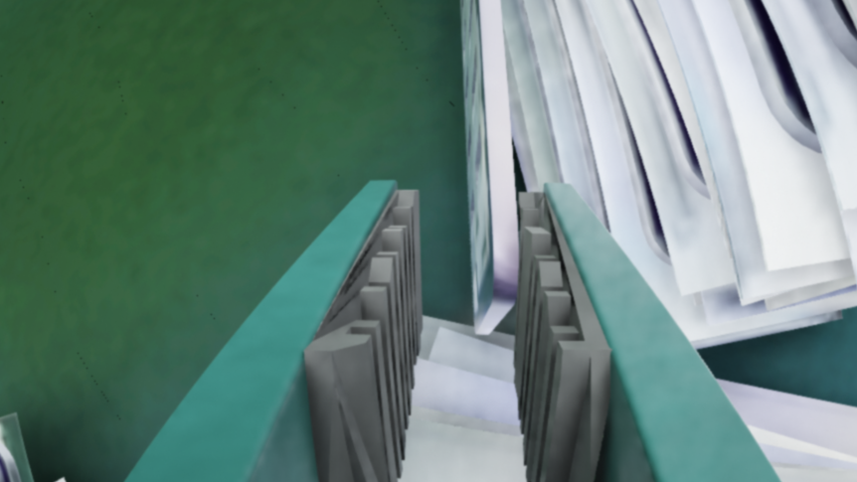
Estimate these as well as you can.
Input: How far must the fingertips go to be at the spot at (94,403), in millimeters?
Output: 142 mm away.
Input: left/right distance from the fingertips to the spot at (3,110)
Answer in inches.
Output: Estimate: 7.8 in left.
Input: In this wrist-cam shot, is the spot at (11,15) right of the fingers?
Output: No.
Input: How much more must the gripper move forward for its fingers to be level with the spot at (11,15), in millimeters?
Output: Approximately 124 mm.
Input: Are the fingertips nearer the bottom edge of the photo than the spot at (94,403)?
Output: No.
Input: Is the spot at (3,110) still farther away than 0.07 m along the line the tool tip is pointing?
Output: Yes.
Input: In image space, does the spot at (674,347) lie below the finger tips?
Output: Yes.
